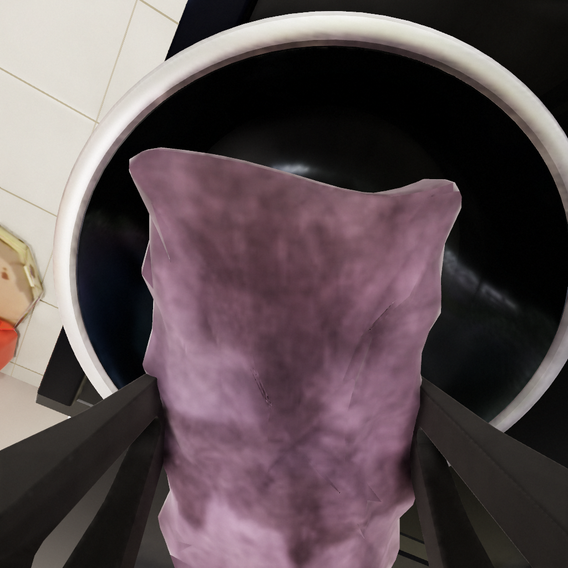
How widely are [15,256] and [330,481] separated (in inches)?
53.99

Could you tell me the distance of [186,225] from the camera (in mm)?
87

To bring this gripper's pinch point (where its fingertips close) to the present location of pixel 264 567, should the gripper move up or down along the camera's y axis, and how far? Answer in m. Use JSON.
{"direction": "down", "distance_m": 0.040}

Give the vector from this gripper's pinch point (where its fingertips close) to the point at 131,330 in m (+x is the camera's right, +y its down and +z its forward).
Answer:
(-0.065, -0.010, 0.055)

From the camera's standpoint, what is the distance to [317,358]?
86 mm

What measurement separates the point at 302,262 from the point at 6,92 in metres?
1.238

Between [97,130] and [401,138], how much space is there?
0.362 feet

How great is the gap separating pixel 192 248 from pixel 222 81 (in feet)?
0.200

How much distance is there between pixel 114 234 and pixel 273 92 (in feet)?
0.256

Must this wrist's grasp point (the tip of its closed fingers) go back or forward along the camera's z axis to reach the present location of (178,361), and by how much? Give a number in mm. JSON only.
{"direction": "back", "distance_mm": 21}

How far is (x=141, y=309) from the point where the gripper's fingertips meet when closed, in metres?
0.090

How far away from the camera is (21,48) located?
95.8 centimetres

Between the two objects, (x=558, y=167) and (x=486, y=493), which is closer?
(x=486, y=493)

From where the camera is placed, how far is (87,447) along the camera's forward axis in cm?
7.0

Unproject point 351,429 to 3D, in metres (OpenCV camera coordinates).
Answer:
(0.015, 0.033, 0.092)

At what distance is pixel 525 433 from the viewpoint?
24.7 centimetres

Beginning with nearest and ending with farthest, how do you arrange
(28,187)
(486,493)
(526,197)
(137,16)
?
(486,493)
(526,197)
(137,16)
(28,187)

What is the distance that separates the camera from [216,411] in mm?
94

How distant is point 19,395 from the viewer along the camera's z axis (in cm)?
137.9

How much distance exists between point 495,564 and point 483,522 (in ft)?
0.175

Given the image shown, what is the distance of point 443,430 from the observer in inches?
3.41

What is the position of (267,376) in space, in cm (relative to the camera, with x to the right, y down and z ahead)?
(-0.3, 2.0, 8.7)

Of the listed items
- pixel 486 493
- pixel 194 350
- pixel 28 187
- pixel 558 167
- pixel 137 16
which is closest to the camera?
pixel 486 493

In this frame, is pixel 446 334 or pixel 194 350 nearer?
pixel 194 350

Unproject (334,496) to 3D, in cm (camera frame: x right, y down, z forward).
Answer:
(1.2, 4.9, 9.4)

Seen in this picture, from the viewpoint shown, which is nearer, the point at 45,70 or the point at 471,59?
the point at 471,59

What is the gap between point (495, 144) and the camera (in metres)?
0.131
